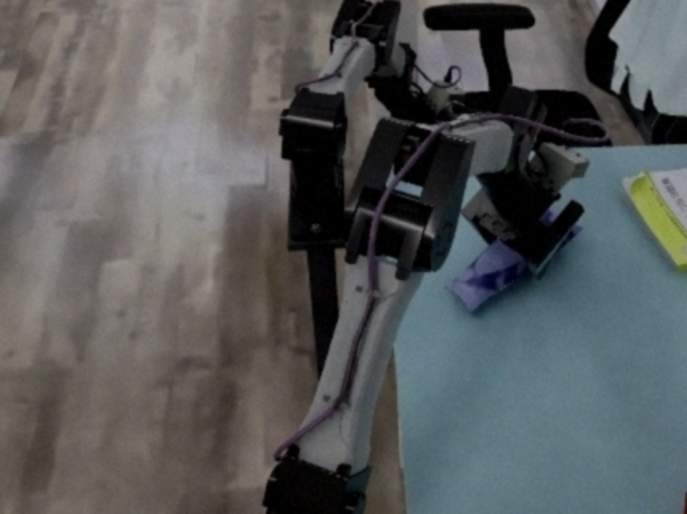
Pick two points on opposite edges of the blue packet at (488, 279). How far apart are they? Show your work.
Physical size ≈ 5.4 cm
Edge pixels: (472, 261), (499, 290)
Size in the image = √((499 - 472)² + (290 - 261)²) = 40 px
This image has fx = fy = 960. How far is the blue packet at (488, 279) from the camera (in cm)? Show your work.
Distance from the camera = focal length × physical size / size in the image = 960 × 5.4 / 40 = 129.6 cm
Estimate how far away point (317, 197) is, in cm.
136.3
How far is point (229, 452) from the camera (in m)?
1.96
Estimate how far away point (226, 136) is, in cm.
276.6
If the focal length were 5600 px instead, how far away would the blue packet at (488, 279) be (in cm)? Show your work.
Distance from the camera = focal length × physical size / size in the image = 5600 × 5.4 / 40 = 756.0 cm
